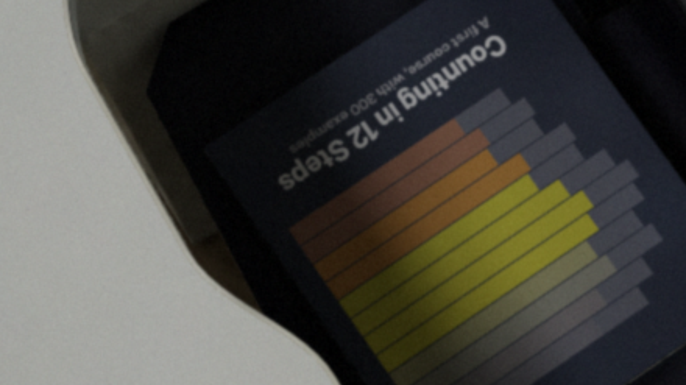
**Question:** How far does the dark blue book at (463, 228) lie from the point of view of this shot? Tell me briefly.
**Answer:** The range from the camera to the dark blue book at (463, 228) is 4.6 ft.

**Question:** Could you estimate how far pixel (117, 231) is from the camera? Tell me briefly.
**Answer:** The depth of pixel (117, 231) is 3.9 ft.

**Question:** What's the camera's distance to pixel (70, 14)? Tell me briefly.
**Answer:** The z-distance from the camera to pixel (70, 14) is 4.0 ft.

